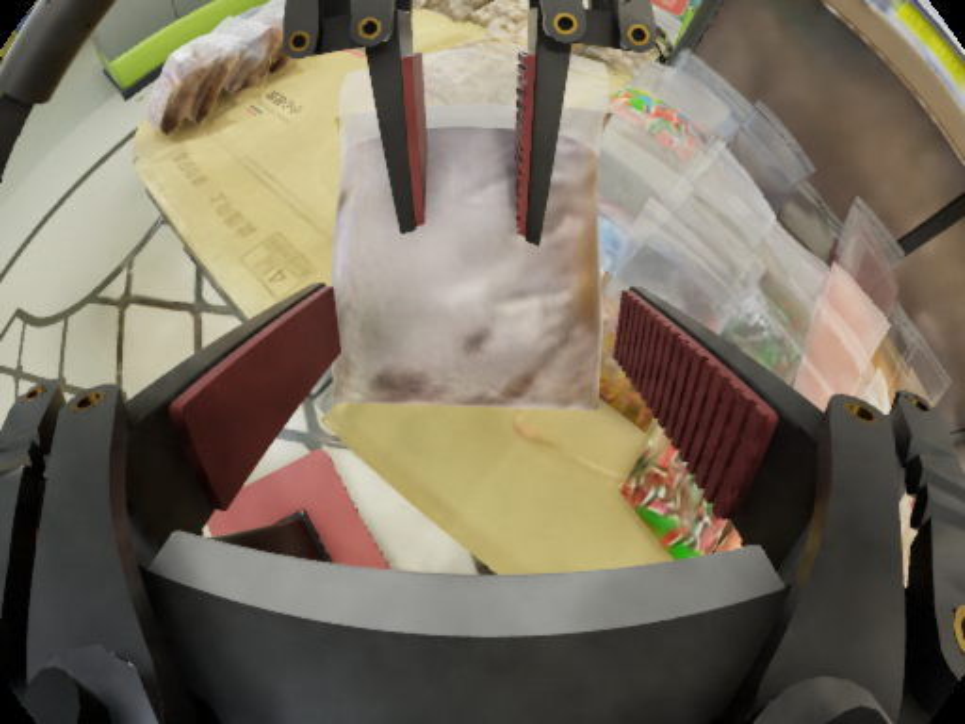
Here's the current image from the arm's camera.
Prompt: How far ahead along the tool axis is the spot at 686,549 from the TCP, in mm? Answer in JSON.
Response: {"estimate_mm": 93}

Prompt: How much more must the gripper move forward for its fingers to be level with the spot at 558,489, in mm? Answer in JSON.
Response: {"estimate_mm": 142}

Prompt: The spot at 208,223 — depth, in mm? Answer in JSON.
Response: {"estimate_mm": 372}

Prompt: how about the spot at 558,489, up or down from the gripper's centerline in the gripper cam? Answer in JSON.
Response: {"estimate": "down"}

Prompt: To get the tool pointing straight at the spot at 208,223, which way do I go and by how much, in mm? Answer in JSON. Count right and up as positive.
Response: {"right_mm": -325, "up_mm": 31}

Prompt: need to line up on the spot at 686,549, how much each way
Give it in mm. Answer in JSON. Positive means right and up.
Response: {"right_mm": 198, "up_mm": -260}

